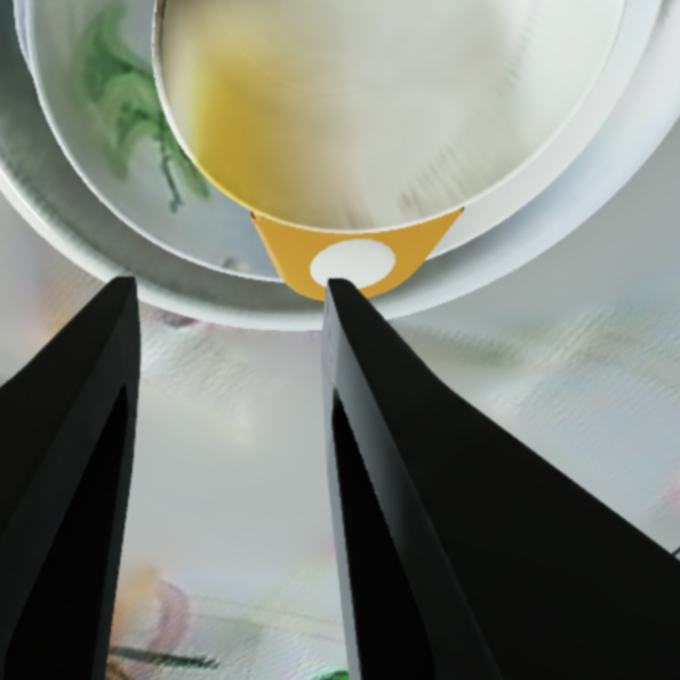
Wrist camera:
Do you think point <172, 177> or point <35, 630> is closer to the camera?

It's point <35, 630>.

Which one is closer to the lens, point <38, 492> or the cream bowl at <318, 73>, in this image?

Point <38, 492> is nearer the lens.

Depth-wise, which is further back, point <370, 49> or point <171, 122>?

Point <370, 49> is farther.

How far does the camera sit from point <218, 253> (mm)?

247 millimetres.

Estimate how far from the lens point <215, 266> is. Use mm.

Estimated at 247 millimetres.

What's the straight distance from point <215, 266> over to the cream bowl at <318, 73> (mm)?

Somewhere around 63 millimetres.

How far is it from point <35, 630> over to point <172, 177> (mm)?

157 millimetres or so.

